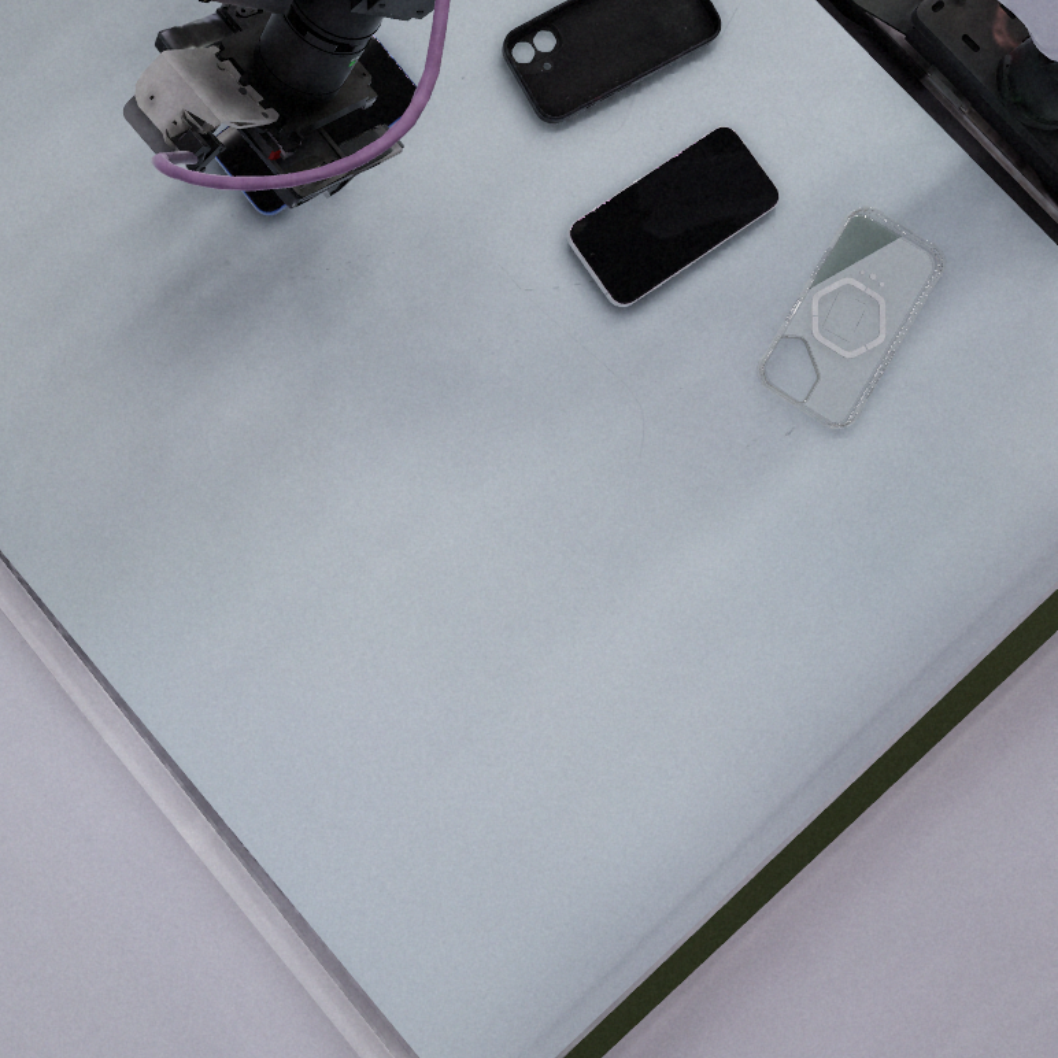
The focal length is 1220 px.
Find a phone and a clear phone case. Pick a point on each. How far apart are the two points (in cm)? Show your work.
Phone: pixel (722, 202), depth ≈ 86.6 cm
Clear phone case: pixel (880, 270), depth ≈ 86.4 cm
Gap in the image plane ≈ 12.2 cm
Depth gap = 86.6 - 86.4 = 0.2 cm
Distance = √(gap in the image plane² + depth gap²) = √(12.2² + 0.2²) = 12.2 cm
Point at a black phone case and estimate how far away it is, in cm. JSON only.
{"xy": [600, 55], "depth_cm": 88.6}
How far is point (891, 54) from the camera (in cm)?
91.1
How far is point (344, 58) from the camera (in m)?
0.706
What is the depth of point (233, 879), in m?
0.817
